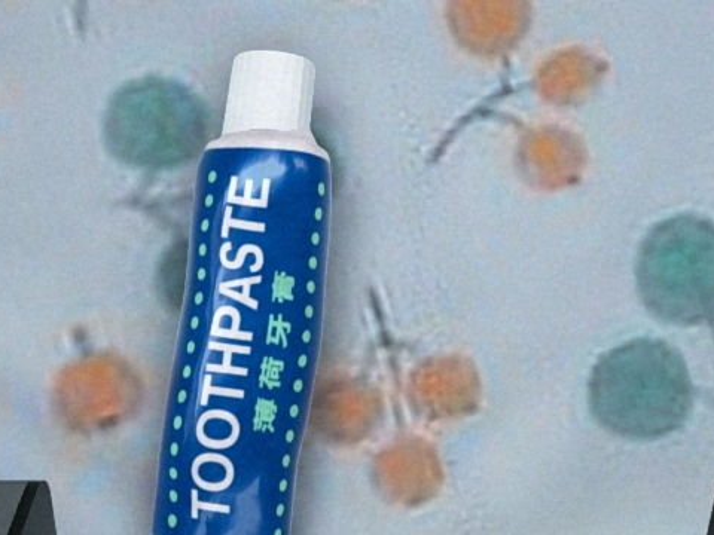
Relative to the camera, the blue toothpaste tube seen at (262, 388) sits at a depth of 27 centimetres.
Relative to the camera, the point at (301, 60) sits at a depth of 29 centimetres.
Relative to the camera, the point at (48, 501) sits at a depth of 13 centimetres.
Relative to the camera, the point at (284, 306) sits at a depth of 28 centimetres.
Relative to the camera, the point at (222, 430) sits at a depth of 27 centimetres.
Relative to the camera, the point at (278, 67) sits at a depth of 28 centimetres.
